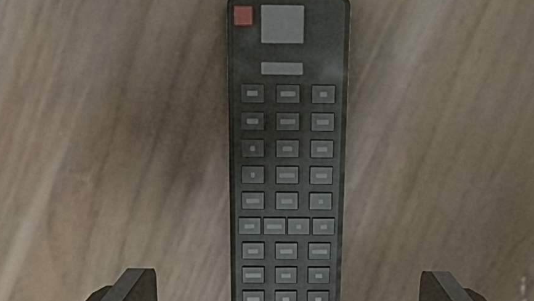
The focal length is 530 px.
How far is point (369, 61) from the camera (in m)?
0.194
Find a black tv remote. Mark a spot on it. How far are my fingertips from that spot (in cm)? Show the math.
Where the fingertips would meet: at (288, 298), depth ≈ 15.1 cm
Black tv remote: at (294, 118), depth ≈ 17.8 cm
Forward = object depth - fingertip depth = 17.8 - 15.1 = 2.7 cm
Right of the fingertips ≈ 0.1 cm
Down from the fingertips ≈ -5.5 cm
Distance = √(forward² + right² + down²) = √(2.7² + 0.1² + (-5.5)²) = 6.1 cm
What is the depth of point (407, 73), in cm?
19.5
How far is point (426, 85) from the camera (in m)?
0.196
